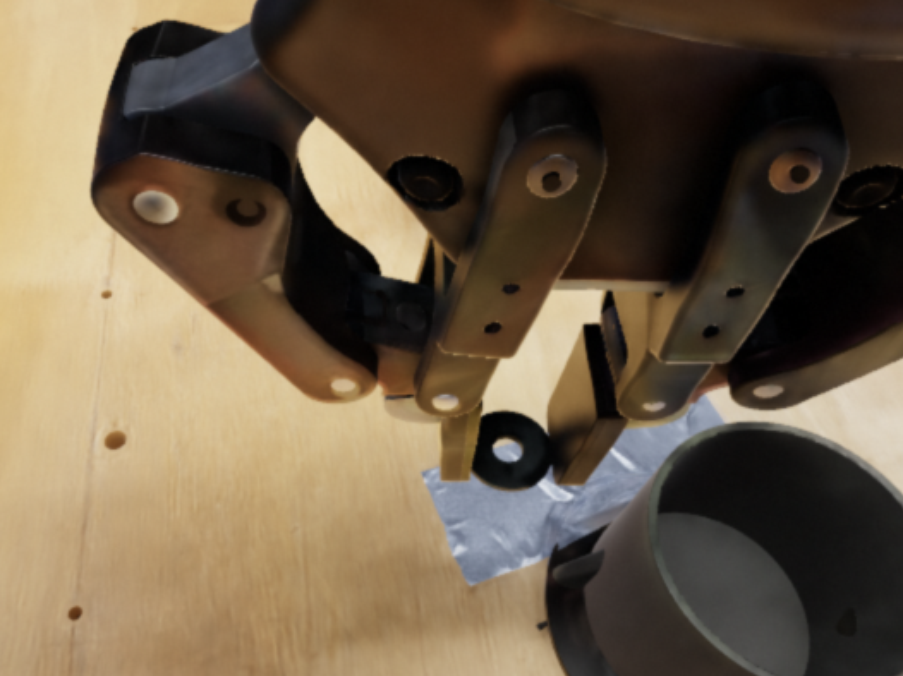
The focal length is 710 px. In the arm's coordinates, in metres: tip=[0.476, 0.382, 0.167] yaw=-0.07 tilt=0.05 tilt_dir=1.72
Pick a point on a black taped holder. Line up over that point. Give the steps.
Black taped holder: pixel (654, 639)
Going straight down, the gripper lands at: (463, 579)
Offset right in the picture ≈ 0.047 m
Offset up in the picture ≈ -0.032 m
Picture right, in the arm's axes = (cos(yaw), sin(yaw)) = (cos(-0.07), sin(-0.07)) = (0.998, -0.070)
Picture up, in the arm's axes = (-sin(yaw), cos(yaw)) = (0.070, 0.998)
Move = offset right × picture right + offset up × picture up = 0.047 × (0.998, -0.070) + (-0.032) × (0.070, 0.998) = (0.045, -0.035) m
New position = tip + move = (0.476, 0.382) + (0.045, -0.035) = (0.521, 0.347) m
Length of the move = √(0.045² + (-0.035)²) = 0.057 m
Already lined up (within 0.02 m)? 0.057 ≥ 0.02, so no
